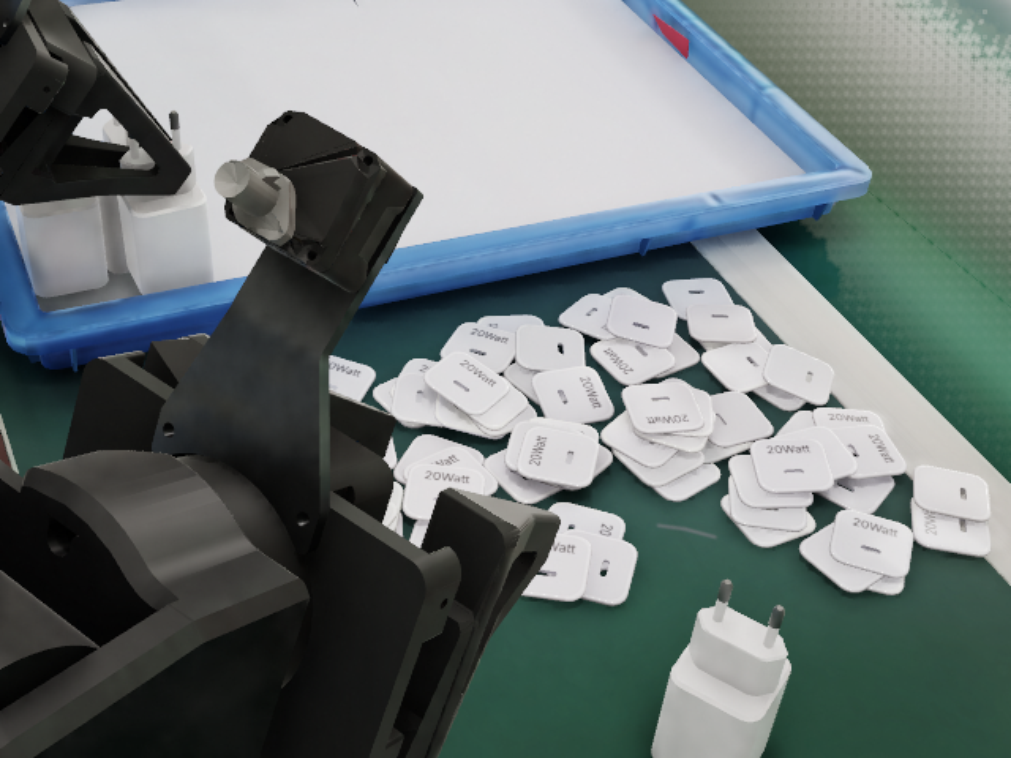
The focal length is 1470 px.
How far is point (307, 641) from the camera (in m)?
0.31
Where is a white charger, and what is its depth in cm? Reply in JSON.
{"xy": [741, 711], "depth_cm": 46.8}
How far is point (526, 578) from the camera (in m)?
0.38
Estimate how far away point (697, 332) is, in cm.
68.2
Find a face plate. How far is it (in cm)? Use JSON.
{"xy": [539, 450], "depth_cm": 60.3}
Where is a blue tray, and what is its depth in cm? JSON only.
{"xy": [790, 123], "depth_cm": 79.4}
